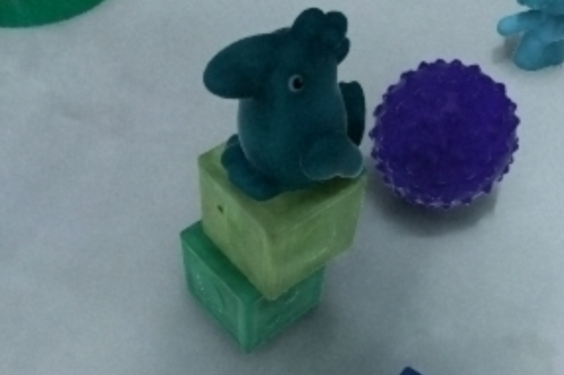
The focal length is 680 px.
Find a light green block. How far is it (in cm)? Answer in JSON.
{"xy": [263, 235], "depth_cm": 28.6}
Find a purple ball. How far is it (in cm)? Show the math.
Pixel: (417, 143)
Opposite edges: (444, 61), (444, 209)
Span in the image = 209 - 61 = 148 px
Physical span ≈ 8.3 cm
Depth = focal length * physical span / span in the image = 680 * 8.3 / 148 = 38.1 cm
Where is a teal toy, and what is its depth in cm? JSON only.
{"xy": [298, 107], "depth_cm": 25.1}
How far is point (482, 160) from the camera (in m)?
0.369
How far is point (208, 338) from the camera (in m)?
0.367
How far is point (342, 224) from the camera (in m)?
0.314
